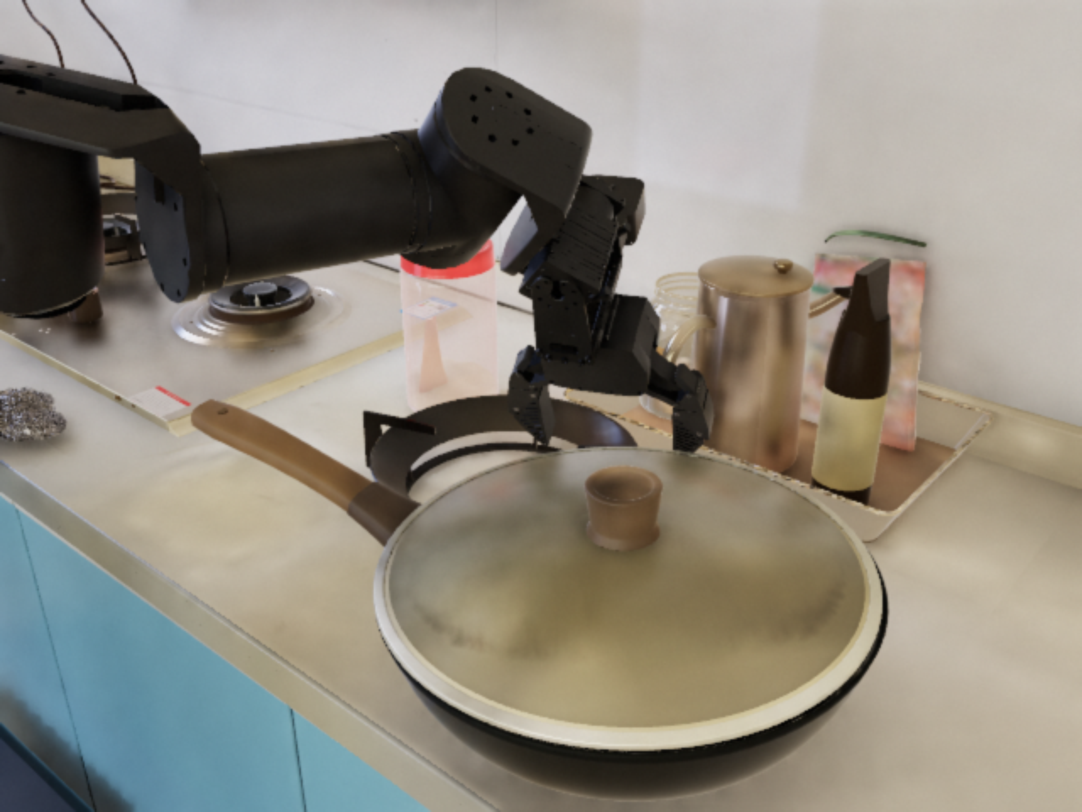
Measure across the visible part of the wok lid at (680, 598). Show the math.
True size ≈ 31.4 cm
Edge pixels: (374, 598), (882, 598)
Apparent size = 882 - 374 = 508 px
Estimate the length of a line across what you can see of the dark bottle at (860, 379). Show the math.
True size ≈ 5.3 cm
Edge pixels: (825, 375), (889, 383)
Apparent size = sqrt((889 - 825)^2 + (383 - 375)^2) = 64 px
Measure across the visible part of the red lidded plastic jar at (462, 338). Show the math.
True size ≈ 9.6 cm
Edge pixels: (404, 341), (496, 337)
Apparent size = sqrt((496 - 404)^2 + (341 - 337)^2) = 92 px
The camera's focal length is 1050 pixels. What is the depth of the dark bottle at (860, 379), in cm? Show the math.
Depth = focal length * true size / apparent size = 1050 * 5.3 / 64 = 87.0 cm
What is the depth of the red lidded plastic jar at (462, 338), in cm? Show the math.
Depth = focal length * true size / apparent size = 1050 * 9.6 / 92 = 109.6 cm
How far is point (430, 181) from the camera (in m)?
0.638
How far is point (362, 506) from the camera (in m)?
0.767
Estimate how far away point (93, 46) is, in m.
1.900
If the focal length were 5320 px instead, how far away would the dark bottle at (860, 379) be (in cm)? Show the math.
Depth = focal length * true size / apparent size = 5320 * 5.3 / 64 = 440.6 cm
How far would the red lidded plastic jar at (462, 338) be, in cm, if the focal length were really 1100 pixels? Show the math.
Depth = focal length * true size / apparent size = 1100 * 9.6 / 92 = 114.8 cm
